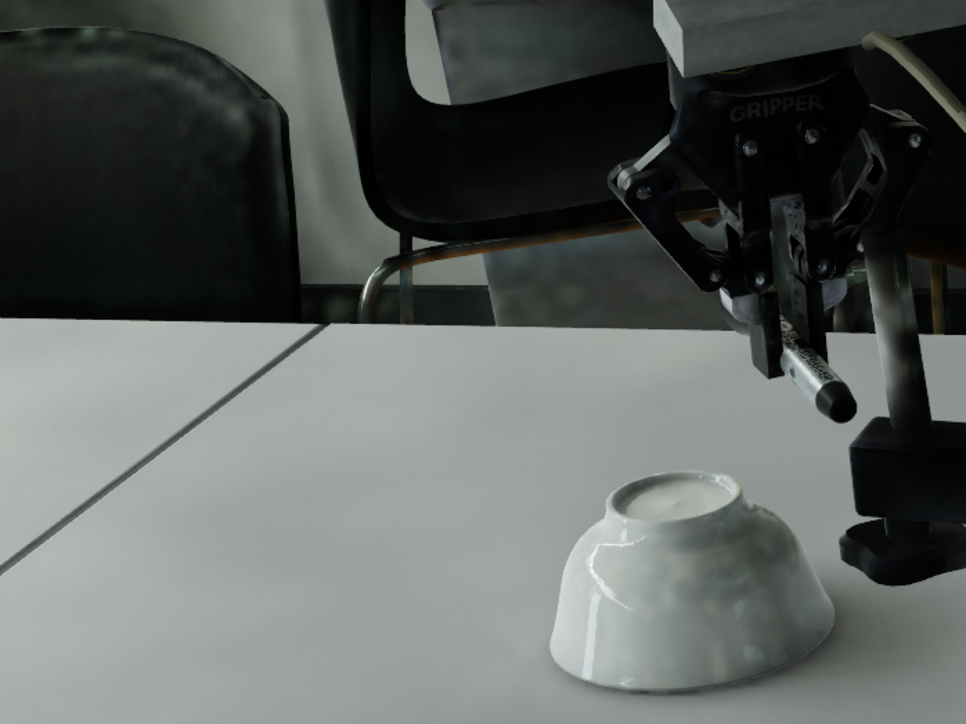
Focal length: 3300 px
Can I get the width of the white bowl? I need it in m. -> About 0.11 meters.
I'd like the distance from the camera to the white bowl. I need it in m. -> About 1.41 meters.
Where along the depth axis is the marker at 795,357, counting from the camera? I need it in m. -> About 1.34 meters.
